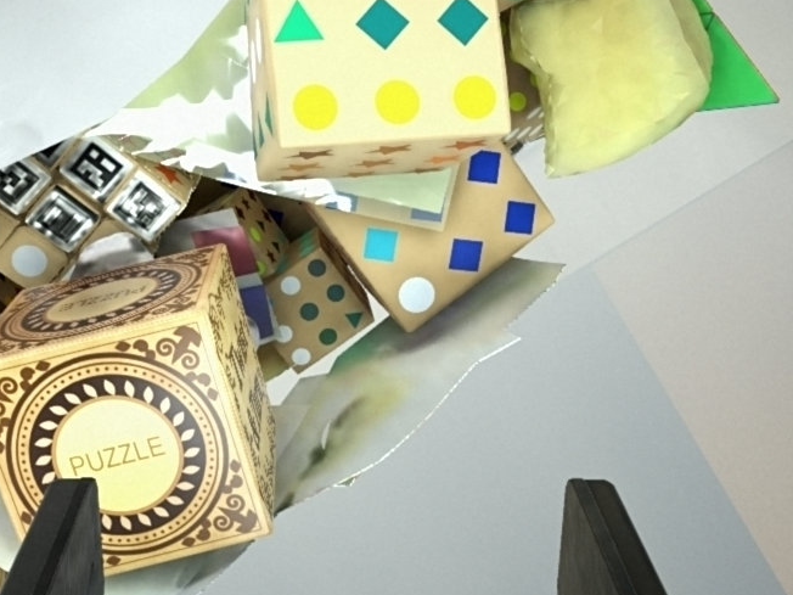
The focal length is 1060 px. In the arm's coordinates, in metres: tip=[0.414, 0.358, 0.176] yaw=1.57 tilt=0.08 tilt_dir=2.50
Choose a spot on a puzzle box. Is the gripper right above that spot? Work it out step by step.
Puzzle box: pixel (175, 376)
Going straight down, the gripper lands at: (296, 204)
Offset right in the picture ≈ -0.030 m
Offset up in the picture ≈ -0.009 m
Picture right, in the arm's axes = (cos(yaw), sin(yaw)) = (cos(1.57), sin(1.57)) = (0.001, 1.000)
Picture up, in the arm's axes = (-sin(yaw), cos(yaw)) = (-1.000, 0.001)
Move = offset right × picture right + offset up × picture up = -0.030 × (0.001, 1.000) + (-0.009) × (-1.000, 0.001) = (0.009, -0.030) m
Goal = tip + move = (0.414, 0.358) + (0.009, -0.030) = (0.423, 0.328) m
Length of the move = √(0.009² + (-0.030)²) = 0.031 m
Lined up (within 0.02 m)? 0.031 ≥ 0.02, so no
